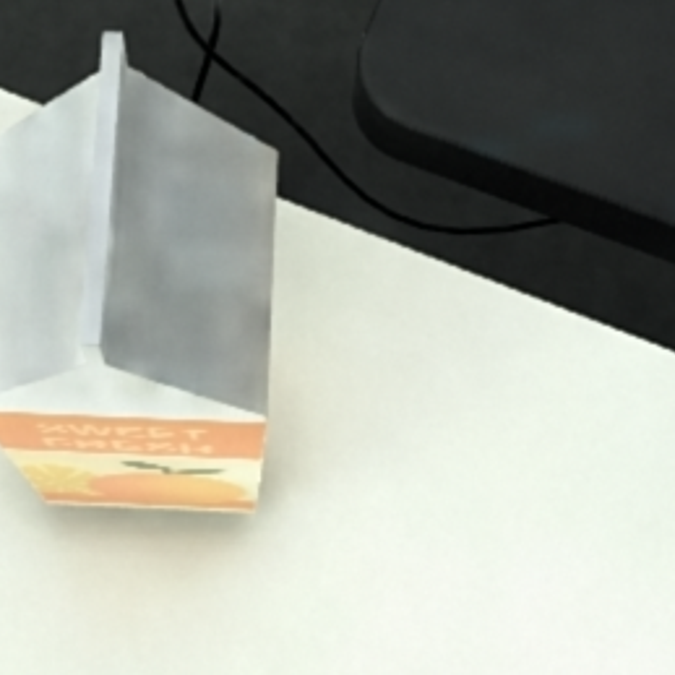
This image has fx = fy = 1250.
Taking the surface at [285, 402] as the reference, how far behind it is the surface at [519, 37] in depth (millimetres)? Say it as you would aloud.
seventy-four millimetres
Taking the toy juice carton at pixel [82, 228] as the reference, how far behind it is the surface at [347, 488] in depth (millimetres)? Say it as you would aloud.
ninety millimetres
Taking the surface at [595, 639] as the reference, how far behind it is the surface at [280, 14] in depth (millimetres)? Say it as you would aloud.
nine hundred twenty-three millimetres
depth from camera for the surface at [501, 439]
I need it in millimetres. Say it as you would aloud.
two hundred forty-one millimetres
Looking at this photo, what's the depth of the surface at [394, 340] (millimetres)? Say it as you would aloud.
two hundred forty-five millimetres
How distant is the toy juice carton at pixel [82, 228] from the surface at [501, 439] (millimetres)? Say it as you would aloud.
one hundred eighteen millimetres
